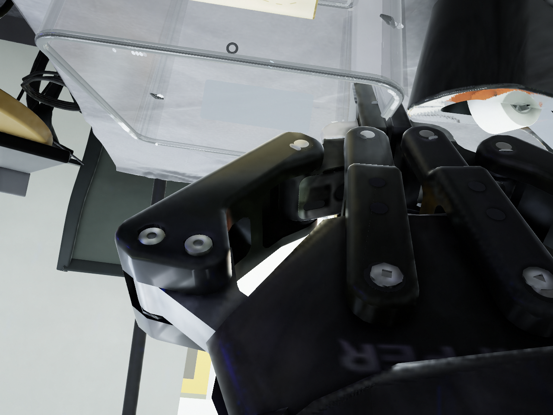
Question: Say the depth of pixel (16, 191). I need it in cm.
Answer: Close to 98.6 cm.

Question: Estimate the camera's range to pixel (272, 409). I need it in cm.
Answer: It's roughly 6.6 cm from the lens.

Question: how far away is pixel (344, 276) from the camera in this shot
I need it in cm.
Answer: Somewhere near 8.6 cm.

